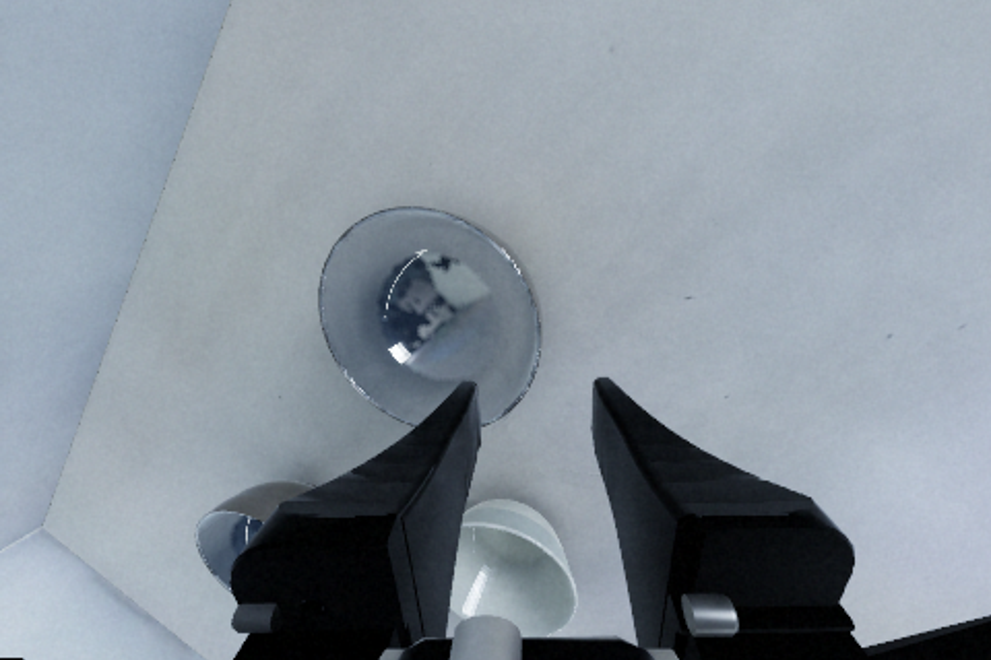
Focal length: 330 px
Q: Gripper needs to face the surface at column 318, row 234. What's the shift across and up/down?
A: 173 mm left; 38 mm up.
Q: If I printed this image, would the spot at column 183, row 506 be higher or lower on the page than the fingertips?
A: Lower.
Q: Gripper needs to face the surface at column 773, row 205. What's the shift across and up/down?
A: 144 mm right; 64 mm up.
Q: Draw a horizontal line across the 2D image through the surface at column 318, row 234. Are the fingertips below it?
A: Yes.
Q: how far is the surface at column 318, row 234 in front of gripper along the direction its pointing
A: 170 mm.
